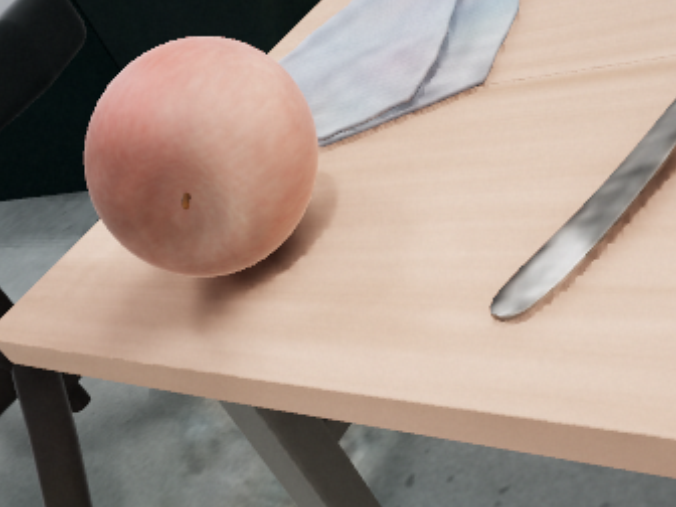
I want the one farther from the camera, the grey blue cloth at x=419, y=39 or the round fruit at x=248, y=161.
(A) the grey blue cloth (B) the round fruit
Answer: A
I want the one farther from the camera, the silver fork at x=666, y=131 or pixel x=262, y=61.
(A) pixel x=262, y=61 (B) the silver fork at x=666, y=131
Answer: A
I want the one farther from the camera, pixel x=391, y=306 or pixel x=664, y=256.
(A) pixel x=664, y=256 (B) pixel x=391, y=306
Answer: B
